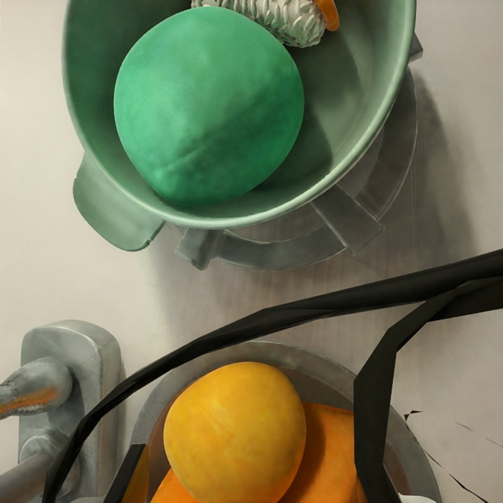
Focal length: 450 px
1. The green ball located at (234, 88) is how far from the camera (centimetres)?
13.2 centimeters.
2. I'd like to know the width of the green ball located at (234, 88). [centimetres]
6.2 centimeters.
